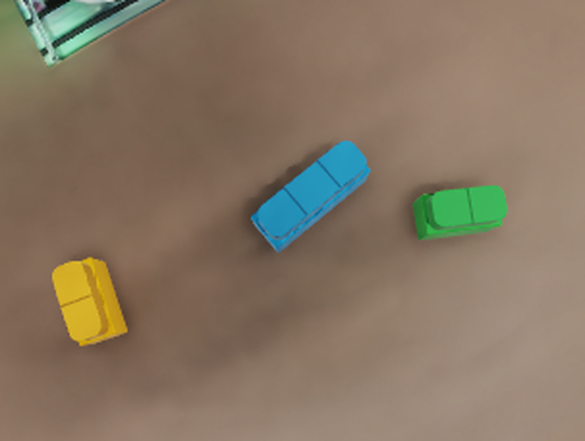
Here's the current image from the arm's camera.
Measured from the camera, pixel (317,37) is 51.8 cm away.
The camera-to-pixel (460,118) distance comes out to 50.7 cm.
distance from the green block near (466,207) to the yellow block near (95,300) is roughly 28.4 cm
